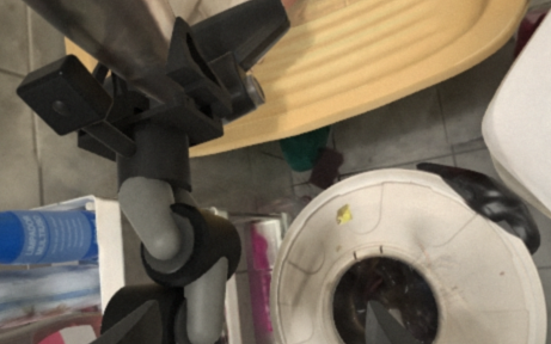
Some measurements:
So how far away from us is the blue bottle seen at x=18, y=232 in this picture?
513mm

So how far away from us is the surface at x=1, y=245 in this picture?
498mm

So how far away from us is the white round bin lid seen at x=393, y=223 in this picture?
751mm

So how far away from us is the surface at x=357, y=270 in this picture?
933mm

So how far away from us is the surface at x=524, y=225 in this picture?
707mm

So how far away from us is the surface at x=146, y=257 in this picture?
334mm

